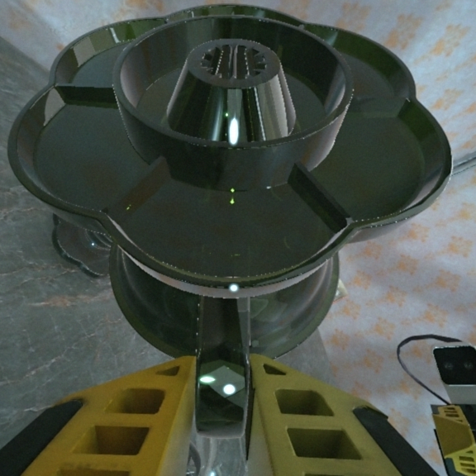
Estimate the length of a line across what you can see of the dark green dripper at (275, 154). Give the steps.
Physical size: about 12.6 cm
Opposite edges: (109, 272), (404, 64)
Size in pixels = sqrt((404 - 109)^2 + (272 - 64)^2) = 361 px
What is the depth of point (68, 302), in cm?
26.0
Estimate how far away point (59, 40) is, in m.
0.345
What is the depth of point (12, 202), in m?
0.257
